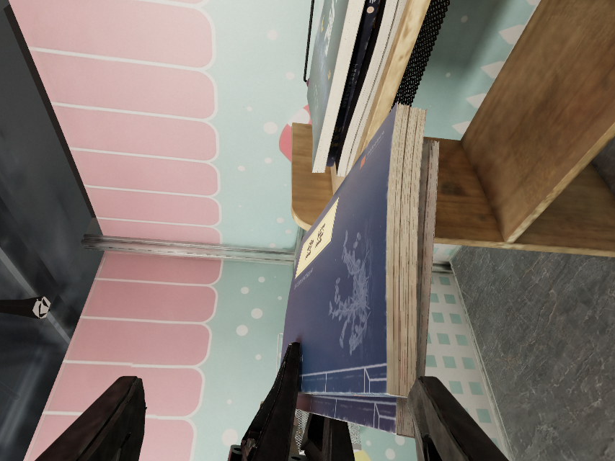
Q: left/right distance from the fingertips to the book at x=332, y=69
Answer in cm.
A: right by 3.6 cm
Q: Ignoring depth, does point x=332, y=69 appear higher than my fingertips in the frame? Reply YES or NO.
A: YES
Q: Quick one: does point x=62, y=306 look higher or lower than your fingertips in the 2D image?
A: higher
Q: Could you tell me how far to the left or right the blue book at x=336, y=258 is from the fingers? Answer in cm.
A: right by 2.7 cm
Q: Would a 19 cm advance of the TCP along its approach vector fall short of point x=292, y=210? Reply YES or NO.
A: YES
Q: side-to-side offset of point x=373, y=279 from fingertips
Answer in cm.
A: right by 3.7 cm
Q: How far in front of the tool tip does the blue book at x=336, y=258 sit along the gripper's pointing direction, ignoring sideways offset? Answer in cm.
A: around 11.3 cm
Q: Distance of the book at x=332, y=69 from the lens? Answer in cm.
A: around 32.5 cm
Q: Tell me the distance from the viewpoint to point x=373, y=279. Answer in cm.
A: around 15.8 cm
